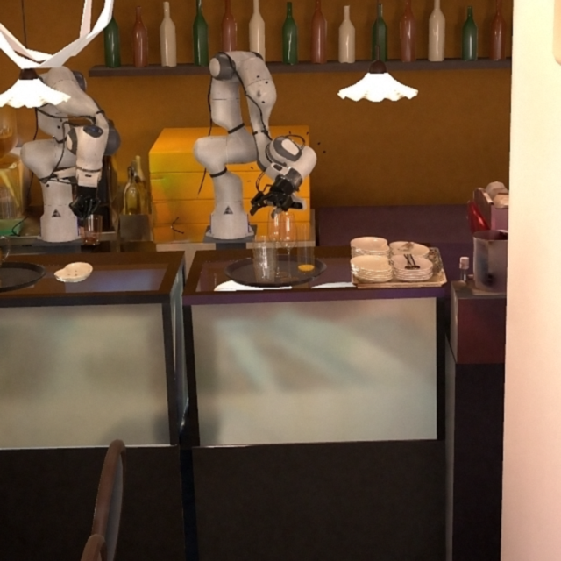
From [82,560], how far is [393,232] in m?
2.967

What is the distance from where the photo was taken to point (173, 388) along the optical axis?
4.400m

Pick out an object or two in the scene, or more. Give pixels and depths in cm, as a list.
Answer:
- dark round tray (27, 278): 453.3 cm
- kidney shaped plate (80, 266): 460.5 cm
- stacked clear tumblers (267, 268): 434.0 cm
- tall glass (302, 231): 440.7 cm
- drinking glass (92, 228): 445.3 cm

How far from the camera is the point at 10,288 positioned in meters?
4.386

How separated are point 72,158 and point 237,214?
66.0 centimetres

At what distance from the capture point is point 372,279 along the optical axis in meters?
4.296

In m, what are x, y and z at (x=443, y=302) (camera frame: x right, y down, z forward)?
(0.539, 0.074, 4.283)

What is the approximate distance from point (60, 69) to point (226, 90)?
635 mm

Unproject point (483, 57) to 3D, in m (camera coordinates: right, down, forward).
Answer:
(0.945, -1.038, 6.018)

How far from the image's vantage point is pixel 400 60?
596.2 cm

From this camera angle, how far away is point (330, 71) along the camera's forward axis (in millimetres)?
5862

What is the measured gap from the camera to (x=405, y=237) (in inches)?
221.73

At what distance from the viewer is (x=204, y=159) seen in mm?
4882

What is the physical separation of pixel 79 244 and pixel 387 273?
1313 mm

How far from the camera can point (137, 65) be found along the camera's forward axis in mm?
5941

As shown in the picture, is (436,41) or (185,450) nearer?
(185,450)

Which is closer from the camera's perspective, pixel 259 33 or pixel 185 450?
pixel 185 450

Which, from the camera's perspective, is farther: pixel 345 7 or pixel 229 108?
pixel 345 7
